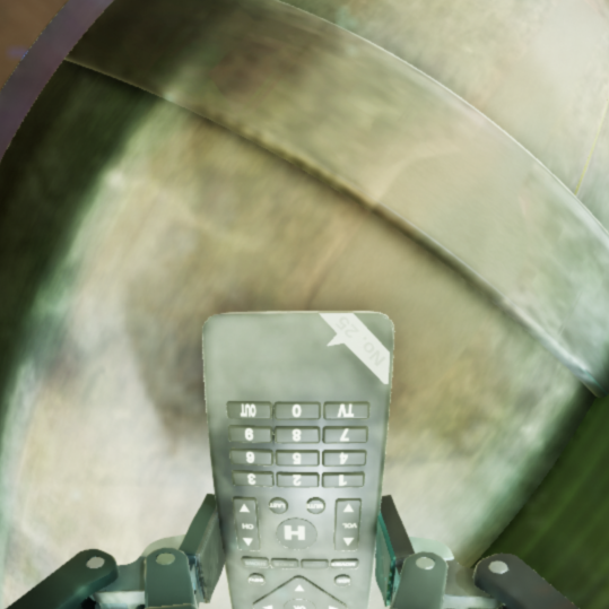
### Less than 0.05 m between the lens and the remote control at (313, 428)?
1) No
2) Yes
1

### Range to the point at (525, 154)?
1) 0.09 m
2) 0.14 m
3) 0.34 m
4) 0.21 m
2

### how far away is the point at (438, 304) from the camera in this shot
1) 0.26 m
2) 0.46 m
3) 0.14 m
3

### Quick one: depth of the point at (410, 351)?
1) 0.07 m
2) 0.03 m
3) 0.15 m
3

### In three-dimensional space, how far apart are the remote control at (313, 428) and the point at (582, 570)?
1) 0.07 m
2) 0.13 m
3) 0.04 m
2

